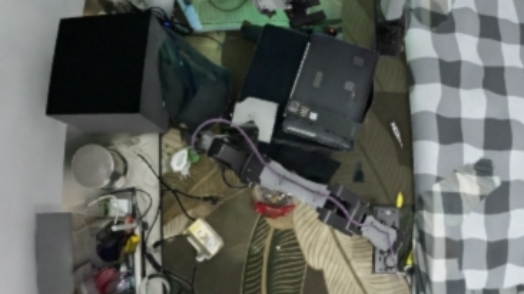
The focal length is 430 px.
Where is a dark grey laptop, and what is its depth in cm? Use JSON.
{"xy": [318, 81], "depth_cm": 124.4}
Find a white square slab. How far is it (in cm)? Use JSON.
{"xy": [267, 115], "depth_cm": 124.6}
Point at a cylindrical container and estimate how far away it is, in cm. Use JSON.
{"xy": [99, 165], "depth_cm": 123.1}
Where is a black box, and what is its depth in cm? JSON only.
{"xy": [103, 49], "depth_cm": 111.3}
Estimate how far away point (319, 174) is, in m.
1.417
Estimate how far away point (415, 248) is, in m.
1.395
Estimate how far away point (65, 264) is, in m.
1.306
